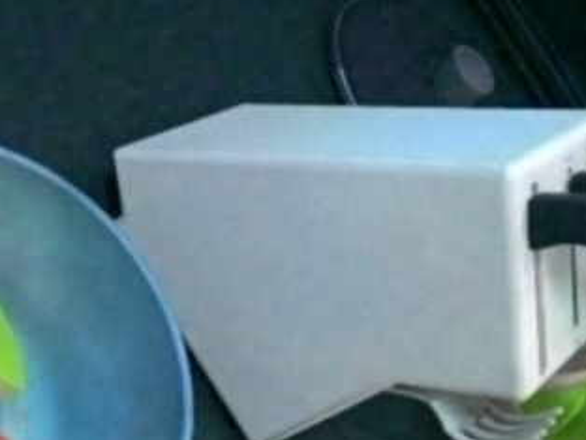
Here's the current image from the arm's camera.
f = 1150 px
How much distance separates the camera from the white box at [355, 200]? 0.32 m
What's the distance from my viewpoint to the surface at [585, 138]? 0.33 m
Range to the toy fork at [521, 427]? 0.33 m
